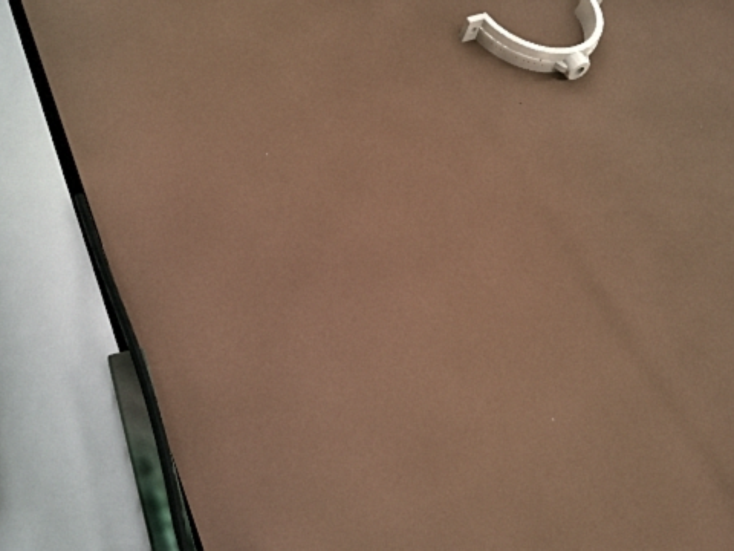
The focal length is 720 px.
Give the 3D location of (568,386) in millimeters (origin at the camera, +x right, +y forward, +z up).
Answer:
(124, 458, -69)

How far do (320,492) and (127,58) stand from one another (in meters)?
0.33

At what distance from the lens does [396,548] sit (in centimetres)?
38.1

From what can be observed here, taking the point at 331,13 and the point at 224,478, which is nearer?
the point at 224,478

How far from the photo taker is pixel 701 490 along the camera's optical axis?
0.44m

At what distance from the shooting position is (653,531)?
421mm

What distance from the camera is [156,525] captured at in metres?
0.34

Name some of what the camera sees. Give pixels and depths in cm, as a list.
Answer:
- small white pipe clamp [473,28]: 59.8 cm

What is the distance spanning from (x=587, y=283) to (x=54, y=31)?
0.42 m

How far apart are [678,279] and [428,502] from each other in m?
0.26

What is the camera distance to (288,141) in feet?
1.66

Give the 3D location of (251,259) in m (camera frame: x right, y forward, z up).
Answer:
(-0.073, 0.449, 0.010)

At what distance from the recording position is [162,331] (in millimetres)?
411

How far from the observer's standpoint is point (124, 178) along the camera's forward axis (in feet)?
1.50

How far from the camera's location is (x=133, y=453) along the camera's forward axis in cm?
36.0

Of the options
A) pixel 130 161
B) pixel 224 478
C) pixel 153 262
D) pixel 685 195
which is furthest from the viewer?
pixel 685 195

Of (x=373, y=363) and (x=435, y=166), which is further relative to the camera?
(x=435, y=166)

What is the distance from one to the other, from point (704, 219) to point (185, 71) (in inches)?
15.85
